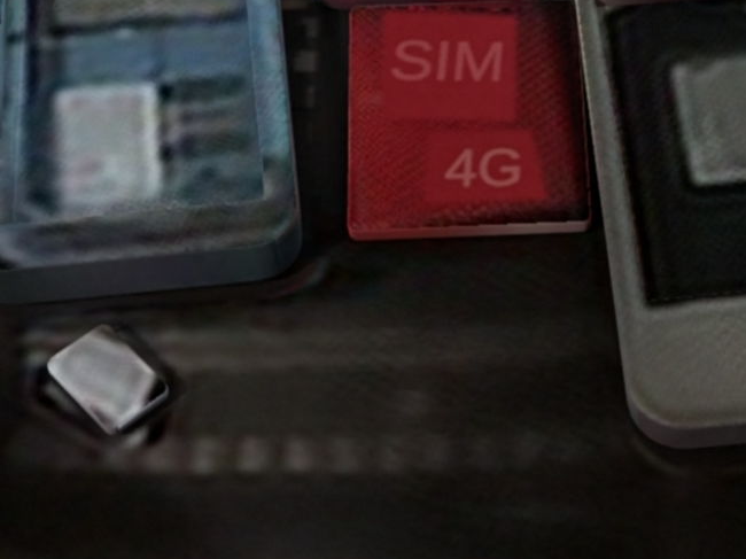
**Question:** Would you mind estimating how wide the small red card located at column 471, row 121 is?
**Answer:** around 0.041 m

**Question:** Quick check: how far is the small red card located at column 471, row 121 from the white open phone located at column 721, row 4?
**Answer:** around 0.050 m

